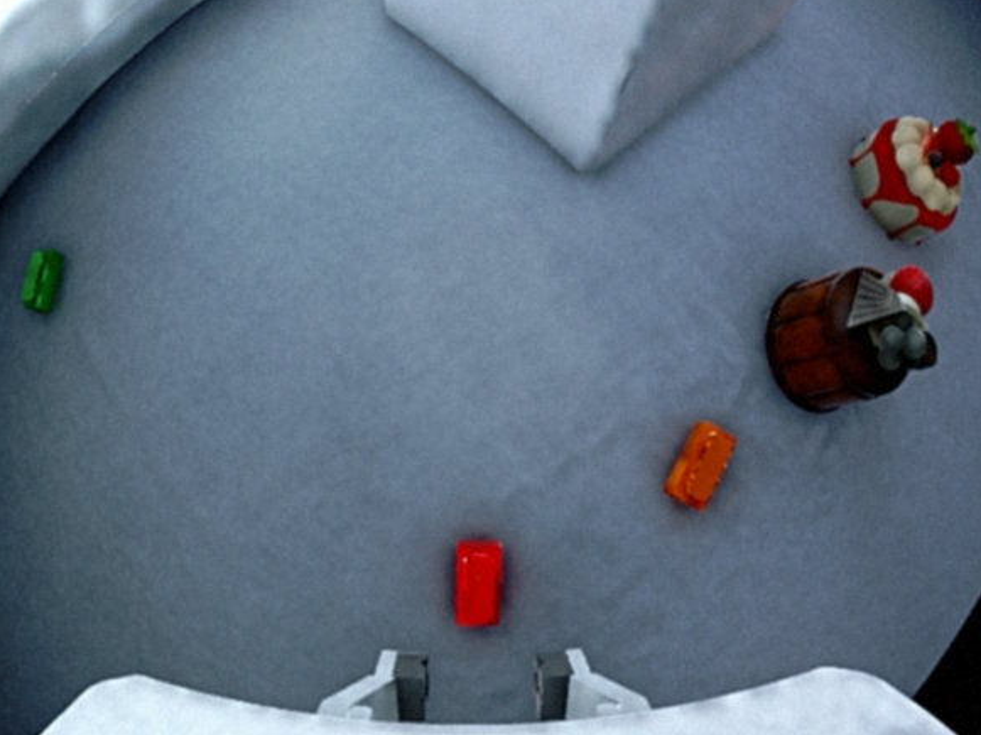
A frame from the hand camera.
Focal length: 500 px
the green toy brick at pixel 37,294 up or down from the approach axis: Up.
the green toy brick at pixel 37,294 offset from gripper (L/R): 0.224 m to the left.
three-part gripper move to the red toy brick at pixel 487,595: 0.002 m to the right, 0.017 m up, 0.023 m forward.
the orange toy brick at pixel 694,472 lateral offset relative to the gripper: 0.080 m to the right.
